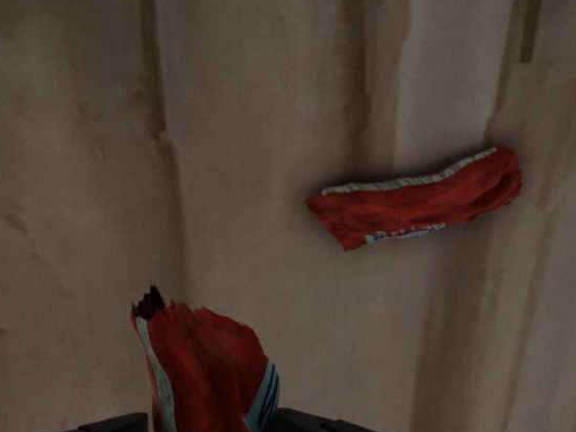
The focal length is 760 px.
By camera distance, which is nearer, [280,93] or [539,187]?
[280,93]

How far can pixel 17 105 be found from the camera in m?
0.302

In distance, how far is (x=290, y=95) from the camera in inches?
12.20

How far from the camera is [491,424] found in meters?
0.418

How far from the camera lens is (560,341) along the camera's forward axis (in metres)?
0.390

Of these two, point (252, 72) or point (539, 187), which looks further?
point (539, 187)

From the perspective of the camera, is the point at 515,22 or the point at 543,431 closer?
the point at 515,22

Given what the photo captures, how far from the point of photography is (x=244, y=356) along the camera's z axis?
0.181 meters

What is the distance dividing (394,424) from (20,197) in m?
0.231

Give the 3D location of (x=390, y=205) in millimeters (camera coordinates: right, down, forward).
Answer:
(42, -4, 321)

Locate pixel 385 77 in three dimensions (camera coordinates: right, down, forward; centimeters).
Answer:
(3.9, -5.6, 30.9)

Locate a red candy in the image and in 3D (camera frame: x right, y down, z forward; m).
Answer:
(191, 410), at (-0.024, 0.047, 0.182)

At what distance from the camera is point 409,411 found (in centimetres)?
41.0

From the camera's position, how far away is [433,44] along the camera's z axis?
11.95 inches

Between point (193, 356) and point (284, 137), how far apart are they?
0.524 feet

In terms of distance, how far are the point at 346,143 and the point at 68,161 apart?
4.68 inches

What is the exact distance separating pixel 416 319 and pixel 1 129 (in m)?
0.213

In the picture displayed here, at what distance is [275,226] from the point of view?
1.123 feet
